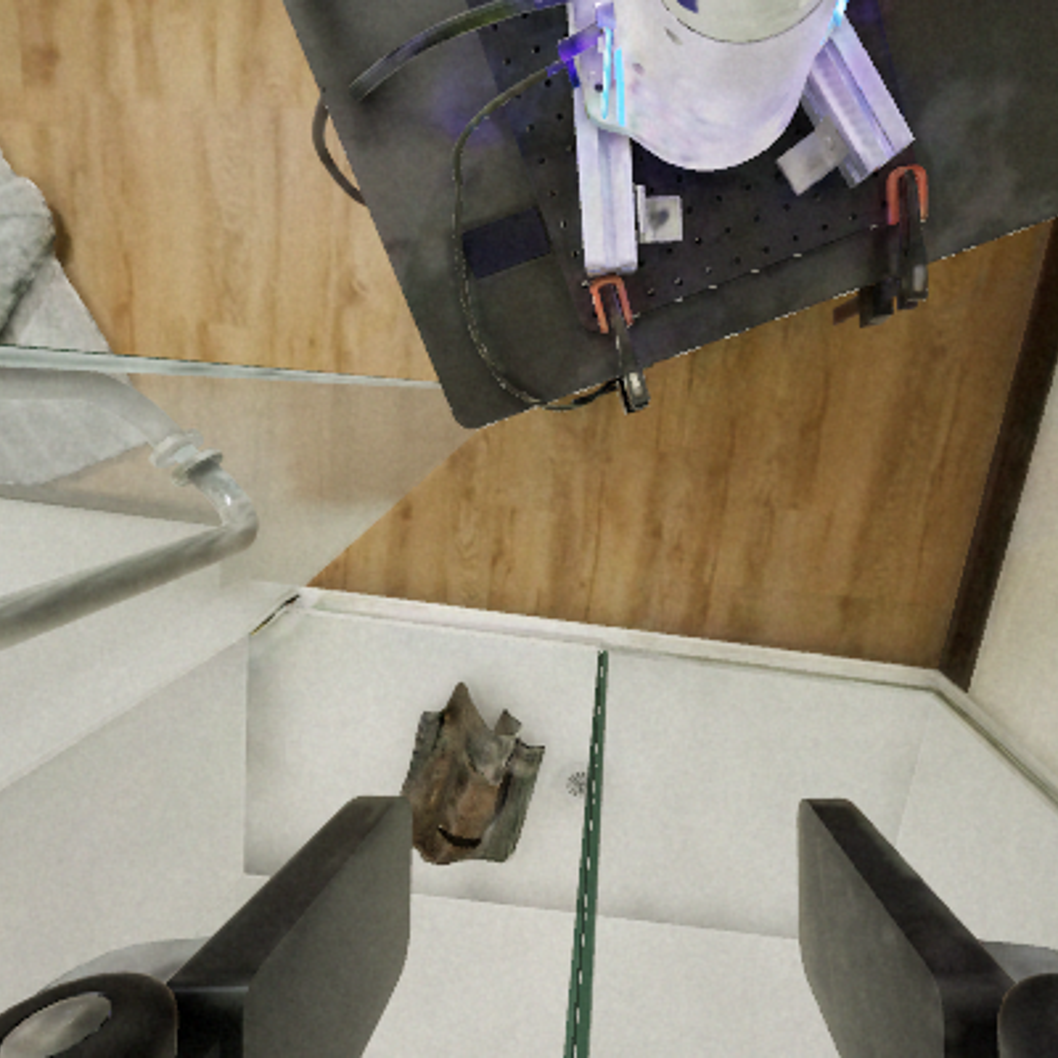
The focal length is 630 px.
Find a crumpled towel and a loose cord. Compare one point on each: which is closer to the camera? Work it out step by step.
Crumpled towel: at (477, 778), depth: about 133.0 cm
Loose cord: at (514, 6), depth: about 43.5 cm
Comparison: 43.5 < 133.0
Closer: loose cord
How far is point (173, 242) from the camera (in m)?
1.233
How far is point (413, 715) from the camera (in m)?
1.423
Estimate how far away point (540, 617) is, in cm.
138.9
